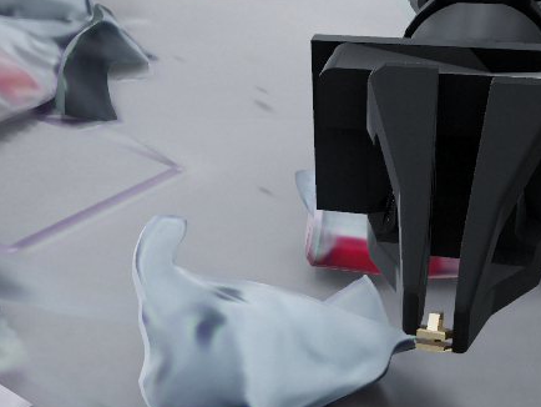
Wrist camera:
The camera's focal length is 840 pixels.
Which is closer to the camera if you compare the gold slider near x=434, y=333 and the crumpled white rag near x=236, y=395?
the gold slider

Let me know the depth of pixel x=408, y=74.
around 239 mm

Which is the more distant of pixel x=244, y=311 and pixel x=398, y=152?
pixel x=244, y=311

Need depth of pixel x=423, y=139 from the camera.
around 223 mm

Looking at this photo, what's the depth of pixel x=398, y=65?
around 242 mm

